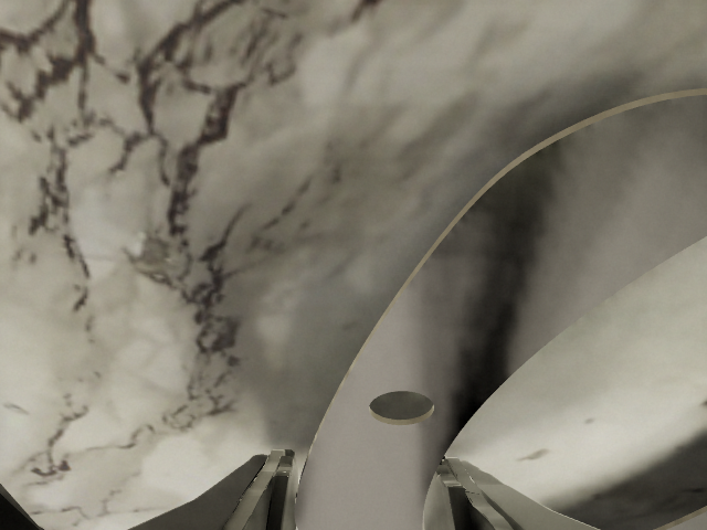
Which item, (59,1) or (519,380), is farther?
(519,380)

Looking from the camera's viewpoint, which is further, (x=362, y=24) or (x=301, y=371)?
(x=301, y=371)

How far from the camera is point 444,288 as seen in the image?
3.15 inches

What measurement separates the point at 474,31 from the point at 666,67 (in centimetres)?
2.1

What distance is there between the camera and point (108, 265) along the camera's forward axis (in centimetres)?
10.5

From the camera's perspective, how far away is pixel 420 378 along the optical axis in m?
0.093

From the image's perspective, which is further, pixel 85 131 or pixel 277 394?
pixel 277 394

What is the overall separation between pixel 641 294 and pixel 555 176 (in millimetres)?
46

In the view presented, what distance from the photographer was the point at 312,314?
112 mm

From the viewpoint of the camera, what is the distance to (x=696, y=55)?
7.9cm

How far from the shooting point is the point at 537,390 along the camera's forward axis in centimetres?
12.5

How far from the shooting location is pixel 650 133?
0.064m

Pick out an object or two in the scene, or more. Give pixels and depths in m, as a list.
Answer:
- flat ring shaped plate [641, 205]: 0.071 m

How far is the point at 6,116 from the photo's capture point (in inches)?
3.43

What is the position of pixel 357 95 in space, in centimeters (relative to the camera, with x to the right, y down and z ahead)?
(0.0, -1.9, 8.4)

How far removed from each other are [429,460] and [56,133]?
0.068m

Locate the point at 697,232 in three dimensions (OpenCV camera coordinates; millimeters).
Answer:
(34, -3, 73)

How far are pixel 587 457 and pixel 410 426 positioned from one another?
0.181 ft
